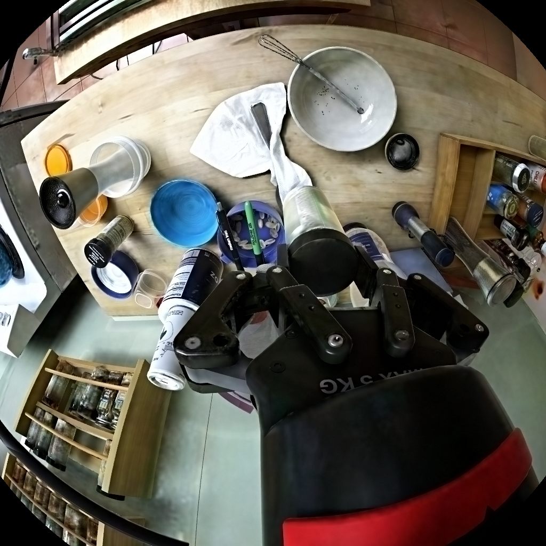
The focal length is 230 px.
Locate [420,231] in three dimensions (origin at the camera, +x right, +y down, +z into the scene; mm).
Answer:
(220, -62, 297)

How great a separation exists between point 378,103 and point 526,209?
35.9 cm

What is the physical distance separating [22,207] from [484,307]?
1.296 meters

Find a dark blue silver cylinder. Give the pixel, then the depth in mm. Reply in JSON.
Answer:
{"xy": [411, 223], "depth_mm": 320}

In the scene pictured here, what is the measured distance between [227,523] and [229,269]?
1.498 ft

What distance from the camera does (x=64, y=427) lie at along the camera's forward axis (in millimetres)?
240

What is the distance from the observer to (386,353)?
74 millimetres

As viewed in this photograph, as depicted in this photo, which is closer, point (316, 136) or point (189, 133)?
point (316, 136)

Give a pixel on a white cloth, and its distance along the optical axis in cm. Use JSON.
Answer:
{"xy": [228, 123], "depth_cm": 27.9}

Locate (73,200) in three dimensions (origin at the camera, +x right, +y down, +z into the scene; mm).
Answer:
(-197, -71, 164)

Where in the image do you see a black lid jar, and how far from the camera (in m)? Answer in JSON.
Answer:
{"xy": [307, 206], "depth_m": 0.177}

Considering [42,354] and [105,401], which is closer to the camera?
[105,401]

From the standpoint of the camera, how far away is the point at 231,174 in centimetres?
32.8

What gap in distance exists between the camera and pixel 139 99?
246 mm

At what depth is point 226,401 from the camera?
375mm

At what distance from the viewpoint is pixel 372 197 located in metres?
0.356

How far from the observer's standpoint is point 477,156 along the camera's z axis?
0.273 metres

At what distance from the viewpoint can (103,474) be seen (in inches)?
7.39

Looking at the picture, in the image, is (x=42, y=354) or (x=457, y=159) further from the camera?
(x=42, y=354)

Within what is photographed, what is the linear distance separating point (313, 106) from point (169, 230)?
0.299 m
